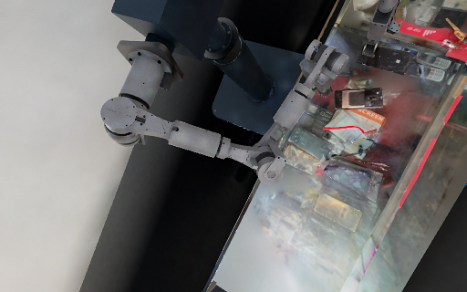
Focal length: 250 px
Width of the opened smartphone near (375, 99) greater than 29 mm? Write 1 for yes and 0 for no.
1

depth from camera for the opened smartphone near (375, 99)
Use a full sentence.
The opened smartphone near (375, 99) sits 865 mm from the camera.

